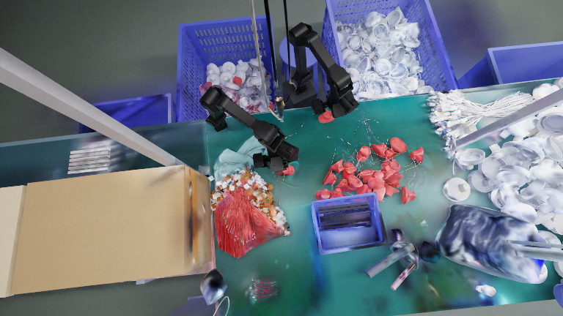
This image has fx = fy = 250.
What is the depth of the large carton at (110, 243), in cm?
89.3
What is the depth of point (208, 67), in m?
1.919
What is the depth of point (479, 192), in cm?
114.2
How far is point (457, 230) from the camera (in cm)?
105.2
